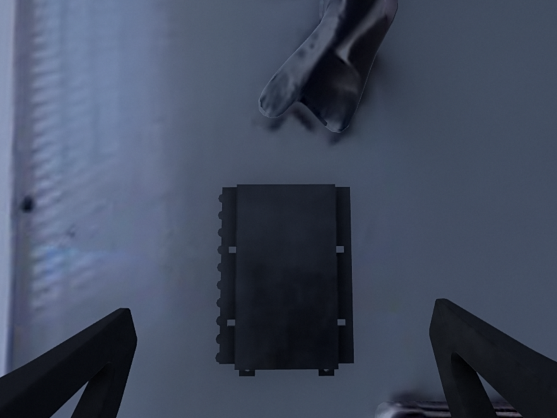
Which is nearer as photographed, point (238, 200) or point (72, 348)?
point (72, 348)

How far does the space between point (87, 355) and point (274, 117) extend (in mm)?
142

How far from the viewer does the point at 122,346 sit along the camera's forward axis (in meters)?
0.107

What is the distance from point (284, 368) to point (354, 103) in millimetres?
136

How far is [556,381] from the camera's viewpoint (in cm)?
6.4

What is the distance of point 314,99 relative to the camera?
0.192m

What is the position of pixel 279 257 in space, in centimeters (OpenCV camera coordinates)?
(0.1, 2.4, 18.6)

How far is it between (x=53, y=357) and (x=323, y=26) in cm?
18.0

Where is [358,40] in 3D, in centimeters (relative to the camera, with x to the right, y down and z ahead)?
(4.1, -8.7, 18.9)

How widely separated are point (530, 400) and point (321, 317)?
0.392ft

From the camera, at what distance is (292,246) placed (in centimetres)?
18.7

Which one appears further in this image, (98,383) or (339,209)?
(339,209)

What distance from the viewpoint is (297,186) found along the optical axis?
189 millimetres

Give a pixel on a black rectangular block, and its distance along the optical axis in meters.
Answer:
(270,301), 0.184 meters

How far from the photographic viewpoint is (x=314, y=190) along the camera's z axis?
0.620 ft

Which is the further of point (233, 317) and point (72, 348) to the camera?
point (233, 317)

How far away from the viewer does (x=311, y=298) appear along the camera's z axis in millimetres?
184

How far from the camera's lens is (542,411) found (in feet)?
0.211
